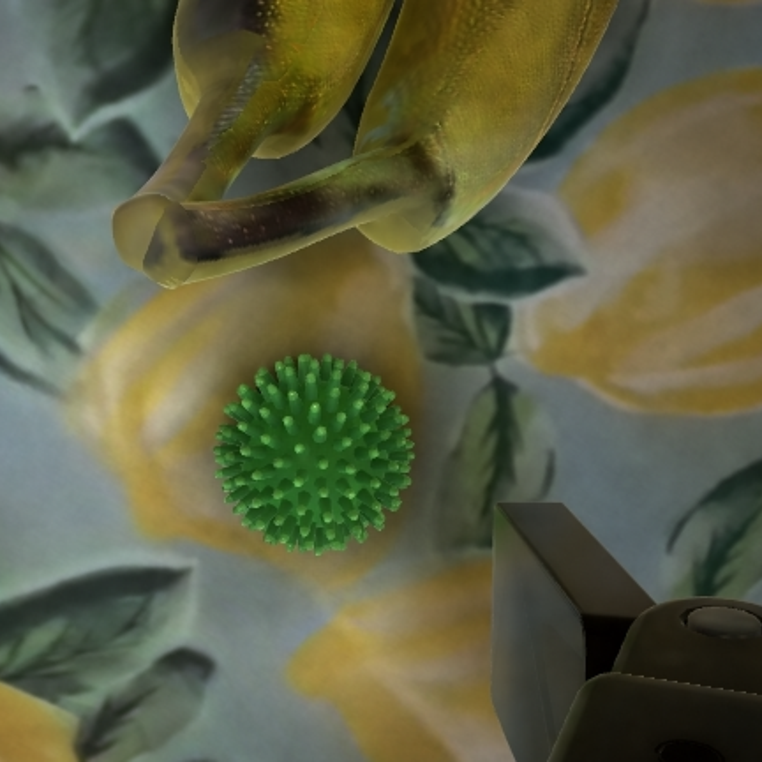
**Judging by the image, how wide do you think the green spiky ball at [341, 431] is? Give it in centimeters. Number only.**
4

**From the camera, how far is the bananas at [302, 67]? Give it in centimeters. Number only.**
20

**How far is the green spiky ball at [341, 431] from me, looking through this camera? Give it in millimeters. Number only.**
225

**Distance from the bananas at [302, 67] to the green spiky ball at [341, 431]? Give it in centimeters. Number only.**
7

